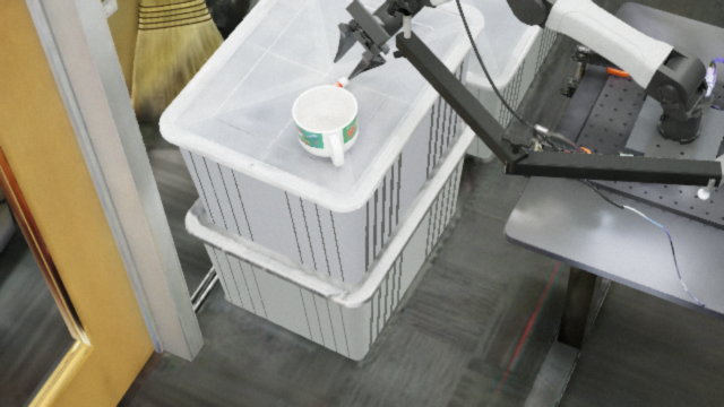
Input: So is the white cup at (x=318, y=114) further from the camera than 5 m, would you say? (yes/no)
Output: No.
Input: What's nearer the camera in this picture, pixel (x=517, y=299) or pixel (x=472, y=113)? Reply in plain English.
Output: Pixel (x=472, y=113), it seems.
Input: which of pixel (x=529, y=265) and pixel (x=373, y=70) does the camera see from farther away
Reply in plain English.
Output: Pixel (x=529, y=265), by depth.
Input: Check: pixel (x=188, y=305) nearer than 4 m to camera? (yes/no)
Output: Yes.
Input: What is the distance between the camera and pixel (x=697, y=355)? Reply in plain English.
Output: 2.53 m.
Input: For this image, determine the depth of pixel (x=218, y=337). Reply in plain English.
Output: About 2.61 m from the camera.
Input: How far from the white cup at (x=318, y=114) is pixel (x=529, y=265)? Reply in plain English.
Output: 0.78 m
